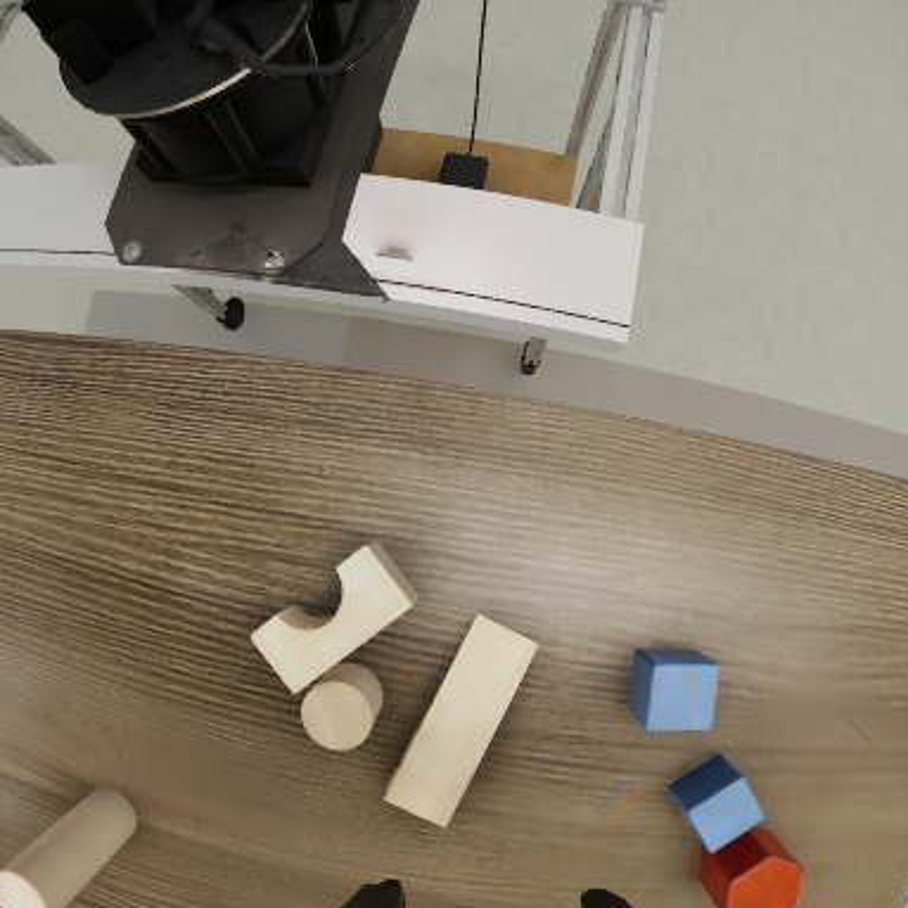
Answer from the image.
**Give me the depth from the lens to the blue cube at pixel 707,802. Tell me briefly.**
25.1cm or so.

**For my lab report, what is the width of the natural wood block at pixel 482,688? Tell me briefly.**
Around 3.0cm, I'd say.

